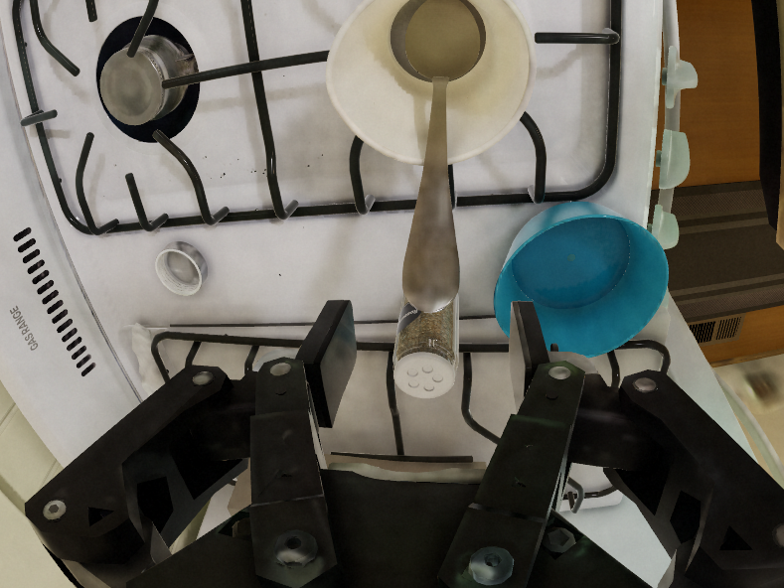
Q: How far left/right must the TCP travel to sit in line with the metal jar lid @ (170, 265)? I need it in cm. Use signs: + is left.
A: 23.5
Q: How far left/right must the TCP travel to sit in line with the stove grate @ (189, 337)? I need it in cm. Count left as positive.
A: 22.3
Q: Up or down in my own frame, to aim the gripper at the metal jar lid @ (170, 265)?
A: down
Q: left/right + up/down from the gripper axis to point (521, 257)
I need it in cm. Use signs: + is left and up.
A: [-5.2, -5.8]
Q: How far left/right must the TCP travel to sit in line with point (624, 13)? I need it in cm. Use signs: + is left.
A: -11.2
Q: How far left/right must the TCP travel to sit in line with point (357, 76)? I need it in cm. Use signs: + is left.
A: 4.2
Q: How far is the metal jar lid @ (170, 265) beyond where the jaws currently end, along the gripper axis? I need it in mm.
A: 203
